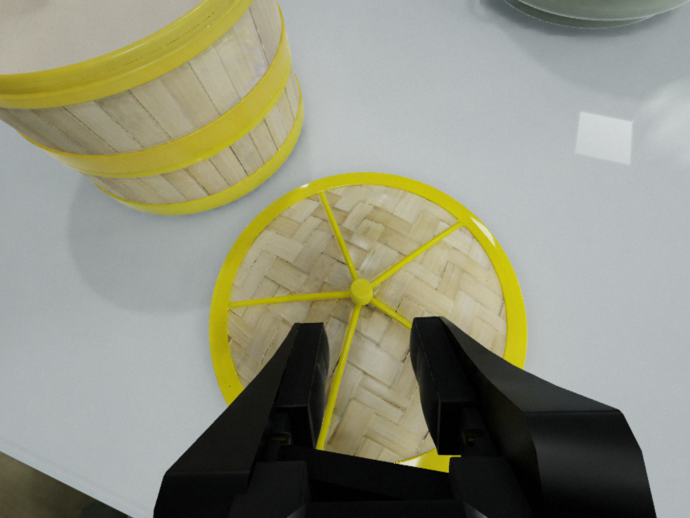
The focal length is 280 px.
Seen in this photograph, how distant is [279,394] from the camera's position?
0.263 feet

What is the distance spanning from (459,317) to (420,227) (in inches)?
2.60

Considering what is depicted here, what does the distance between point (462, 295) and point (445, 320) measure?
0.275 feet

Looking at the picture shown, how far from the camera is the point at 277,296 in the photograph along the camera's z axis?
0.605 feet

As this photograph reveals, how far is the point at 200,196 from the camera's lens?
0.234 m

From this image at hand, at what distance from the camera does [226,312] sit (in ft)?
0.644

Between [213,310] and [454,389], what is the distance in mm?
173

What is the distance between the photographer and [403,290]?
17.4 cm

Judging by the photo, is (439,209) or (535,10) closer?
(439,209)

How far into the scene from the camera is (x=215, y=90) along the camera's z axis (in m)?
0.174

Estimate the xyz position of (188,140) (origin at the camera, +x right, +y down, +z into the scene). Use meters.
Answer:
(-0.100, -0.077, 0.185)

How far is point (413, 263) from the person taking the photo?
0.599ft

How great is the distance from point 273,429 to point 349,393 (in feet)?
0.324

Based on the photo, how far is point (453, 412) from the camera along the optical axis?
0.240 ft

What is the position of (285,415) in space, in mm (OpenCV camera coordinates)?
(-16, 42, 76)

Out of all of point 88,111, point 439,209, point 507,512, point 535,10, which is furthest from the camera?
point 535,10

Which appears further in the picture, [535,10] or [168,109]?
[535,10]
